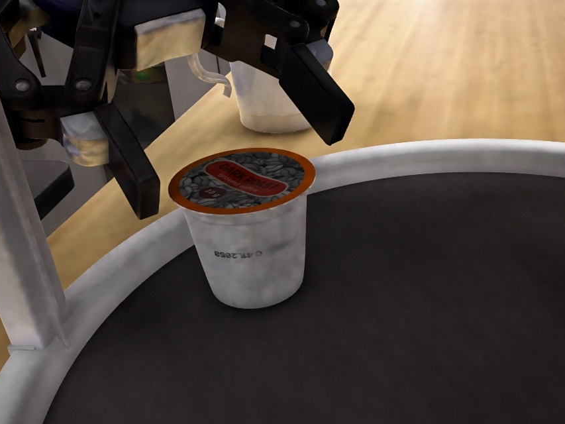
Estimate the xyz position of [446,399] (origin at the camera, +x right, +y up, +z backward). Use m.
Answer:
(0.047, -0.054, -0.184)

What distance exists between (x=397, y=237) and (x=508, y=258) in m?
0.044

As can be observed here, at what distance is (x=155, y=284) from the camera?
249mm

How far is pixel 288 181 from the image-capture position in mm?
217

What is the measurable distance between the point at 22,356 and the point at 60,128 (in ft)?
0.248

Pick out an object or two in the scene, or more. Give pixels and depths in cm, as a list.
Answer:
- white container (222,213): 20.2 cm

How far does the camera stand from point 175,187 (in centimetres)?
22.1

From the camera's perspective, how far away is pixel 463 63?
1.687 ft

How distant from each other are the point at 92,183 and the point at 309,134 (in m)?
1.269

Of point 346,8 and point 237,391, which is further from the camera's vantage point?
point 346,8

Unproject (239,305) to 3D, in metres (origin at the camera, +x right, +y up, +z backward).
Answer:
(-0.015, -0.033, -0.229)

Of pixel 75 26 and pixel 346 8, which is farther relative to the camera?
pixel 346 8

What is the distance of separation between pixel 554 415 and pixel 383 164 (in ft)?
0.509

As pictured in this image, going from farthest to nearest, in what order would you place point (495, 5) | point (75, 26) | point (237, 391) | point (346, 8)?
point (346, 8), point (495, 5), point (75, 26), point (237, 391)

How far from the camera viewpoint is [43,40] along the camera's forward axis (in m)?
1.415

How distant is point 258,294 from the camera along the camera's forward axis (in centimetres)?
22.4

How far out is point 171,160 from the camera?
0.406 metres

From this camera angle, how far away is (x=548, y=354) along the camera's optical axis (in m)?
0.194
